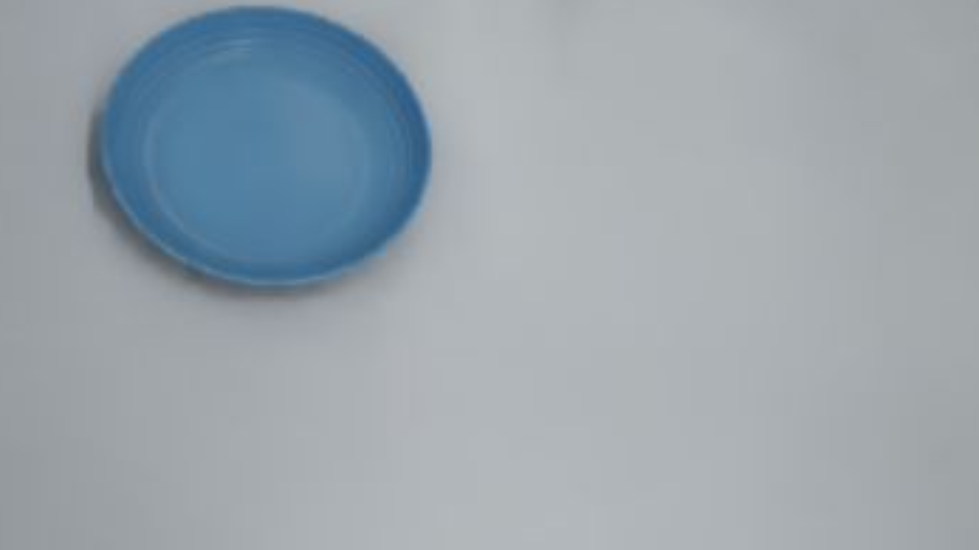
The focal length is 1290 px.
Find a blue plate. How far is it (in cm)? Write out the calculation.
Location: (314, 156)
Edge pixels: (98, 145), (430, 145)
Size in the image = 430 - 98 = 332 px
Actual size: about 19.9 cm
Distance = focal length * actual size / size in the image = 1290 * 19.9 / 332 = 77.3 cm
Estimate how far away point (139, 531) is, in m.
0.667
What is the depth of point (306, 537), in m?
0.682
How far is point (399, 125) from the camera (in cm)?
81.6
